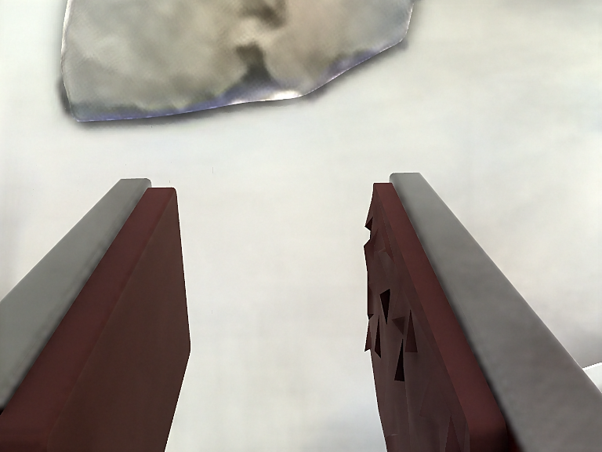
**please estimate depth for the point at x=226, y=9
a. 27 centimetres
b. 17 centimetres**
a. 27 centimetres

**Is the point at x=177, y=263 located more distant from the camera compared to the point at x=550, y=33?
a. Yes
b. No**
b. No

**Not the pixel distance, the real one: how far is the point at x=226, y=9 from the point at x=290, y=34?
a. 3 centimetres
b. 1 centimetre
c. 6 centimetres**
a. 3 centimetres

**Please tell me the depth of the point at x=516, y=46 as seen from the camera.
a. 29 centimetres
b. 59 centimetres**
a. 29 centimetres

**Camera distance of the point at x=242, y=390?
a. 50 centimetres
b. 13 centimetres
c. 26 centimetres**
c. 26 centimetres

